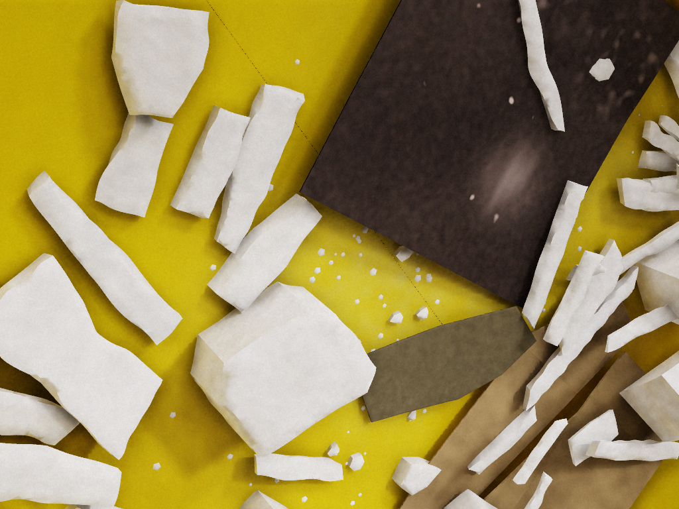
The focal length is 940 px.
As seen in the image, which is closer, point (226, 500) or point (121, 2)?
point (121, 2)

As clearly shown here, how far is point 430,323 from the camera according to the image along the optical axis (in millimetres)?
285

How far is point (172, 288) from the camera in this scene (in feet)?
0.788

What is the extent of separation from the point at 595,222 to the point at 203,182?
13.9 centimetres

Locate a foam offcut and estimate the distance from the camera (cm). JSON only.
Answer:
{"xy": [81, 374], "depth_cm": 22.4}

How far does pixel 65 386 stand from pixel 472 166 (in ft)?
0.412

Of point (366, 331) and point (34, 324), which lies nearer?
point (34, 324)

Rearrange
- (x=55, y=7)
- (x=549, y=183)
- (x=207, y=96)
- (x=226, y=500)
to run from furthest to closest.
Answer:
1. (x=549, y=183)
2. (x=226, y=500)
3. (x=207, y=96)
4. (x=55, y=7)

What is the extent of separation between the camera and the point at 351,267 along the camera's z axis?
26.5cm

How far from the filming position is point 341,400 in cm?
24.9

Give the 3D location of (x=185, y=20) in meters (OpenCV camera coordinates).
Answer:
(-0.034, -0.052, 0.210)

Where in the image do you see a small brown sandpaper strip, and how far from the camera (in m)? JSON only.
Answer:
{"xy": [500, 337], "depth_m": 0.294}

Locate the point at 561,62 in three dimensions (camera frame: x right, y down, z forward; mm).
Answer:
(64, -56, 274)

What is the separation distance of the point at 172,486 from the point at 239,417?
0.038 m

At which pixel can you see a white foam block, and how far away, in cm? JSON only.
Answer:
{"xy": [306, 374], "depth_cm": 24.1}

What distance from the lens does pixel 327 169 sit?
24.2cm

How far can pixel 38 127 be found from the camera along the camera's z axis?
213mm

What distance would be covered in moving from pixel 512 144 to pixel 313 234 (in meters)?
0.066

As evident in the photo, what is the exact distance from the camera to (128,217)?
0.752ft

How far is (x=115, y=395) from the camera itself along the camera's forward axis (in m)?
0.230
